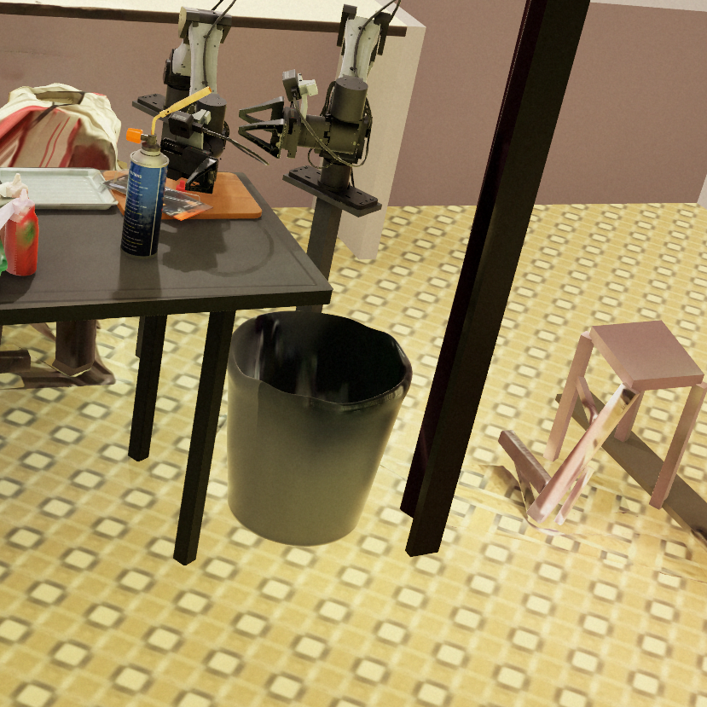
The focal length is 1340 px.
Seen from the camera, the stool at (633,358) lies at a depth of 3.0 m.
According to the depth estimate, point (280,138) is 2.3 m from the camera.
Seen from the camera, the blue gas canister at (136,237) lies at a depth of 2.4 m.
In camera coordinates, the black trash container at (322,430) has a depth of 2.6 m.
